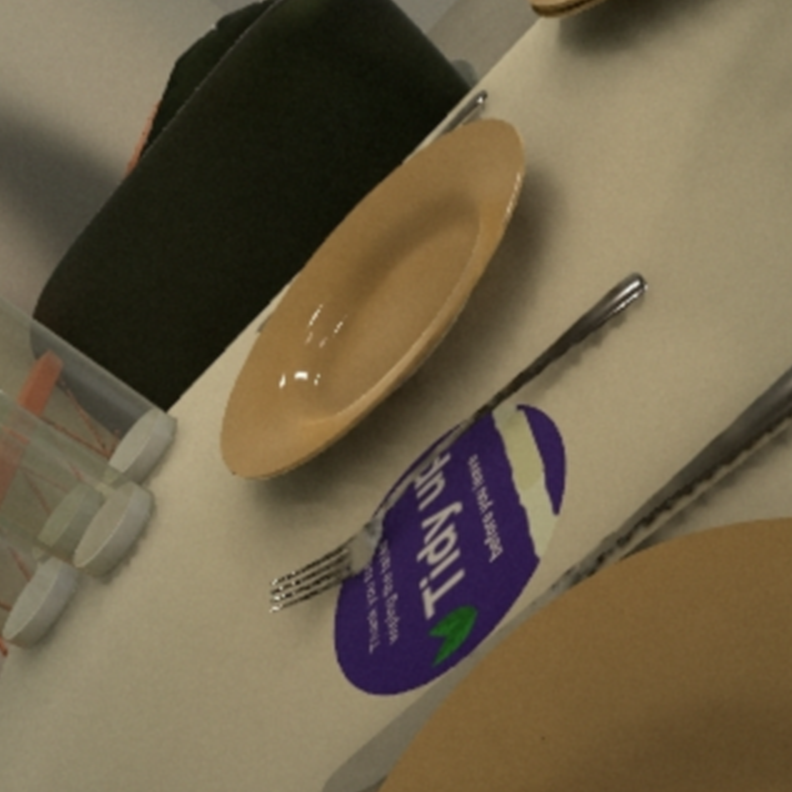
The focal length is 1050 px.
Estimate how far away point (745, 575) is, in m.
0.235
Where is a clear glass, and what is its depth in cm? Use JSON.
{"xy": [26, 478], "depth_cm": 61.5}
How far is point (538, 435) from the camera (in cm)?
38.3
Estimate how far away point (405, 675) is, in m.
0.355
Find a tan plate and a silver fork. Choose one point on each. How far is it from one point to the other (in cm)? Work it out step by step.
Tan plate: at (313, 391), depth ≈ 56.6 cm
Silver fork: at (368, 538), depth ≈ 42.7 cm
Difference across the image ≈ 7.1 cm
Depth difference = 56.6 - 42.7 = 13.9 cm
Straight-line distance = √(difference across the image² + depth difference²) = √(7.1² + 13.9²) = 15.6 cm
